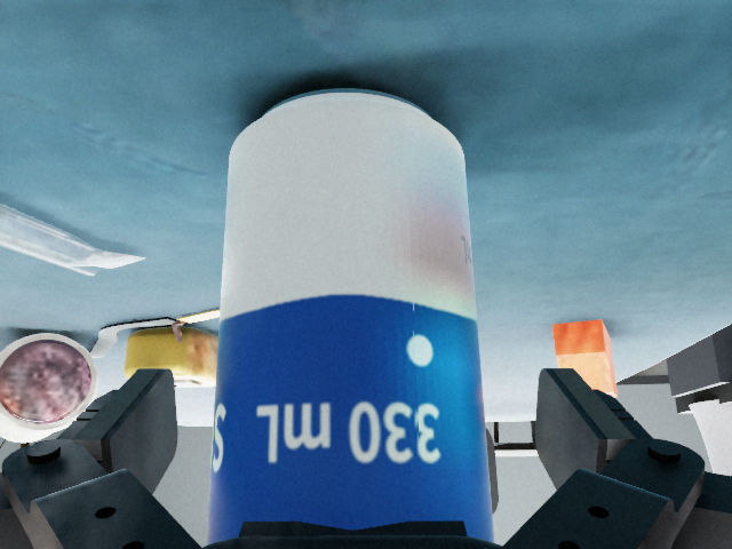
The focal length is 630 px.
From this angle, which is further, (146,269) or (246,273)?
(146,269)

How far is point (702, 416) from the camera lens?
73.5cm

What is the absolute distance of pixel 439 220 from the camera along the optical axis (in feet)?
0.458

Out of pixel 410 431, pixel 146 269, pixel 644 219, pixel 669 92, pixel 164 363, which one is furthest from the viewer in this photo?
pixel 164 363

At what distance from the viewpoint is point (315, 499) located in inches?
4.47

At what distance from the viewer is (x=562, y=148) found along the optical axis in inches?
7.05

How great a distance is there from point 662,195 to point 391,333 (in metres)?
0.133

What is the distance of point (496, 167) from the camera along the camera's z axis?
0.190 metres

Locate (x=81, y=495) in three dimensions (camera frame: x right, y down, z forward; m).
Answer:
(-0.037, 0.029, 0.082)

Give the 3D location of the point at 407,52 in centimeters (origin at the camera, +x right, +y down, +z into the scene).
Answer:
(0.9, -4.9, 13.7)

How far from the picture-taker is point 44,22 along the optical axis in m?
0.128

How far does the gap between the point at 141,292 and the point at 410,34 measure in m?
0.233

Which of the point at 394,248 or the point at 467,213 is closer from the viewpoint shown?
the point at 394,248

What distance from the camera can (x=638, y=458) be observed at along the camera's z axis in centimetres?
10.1

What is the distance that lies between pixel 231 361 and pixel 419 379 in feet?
0.132

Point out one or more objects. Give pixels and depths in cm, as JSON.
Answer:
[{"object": "thin translucent strip", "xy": [69, 253], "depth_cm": 23.3}]

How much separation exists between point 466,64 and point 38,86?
10.1 cm

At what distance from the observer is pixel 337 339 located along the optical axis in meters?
0.123
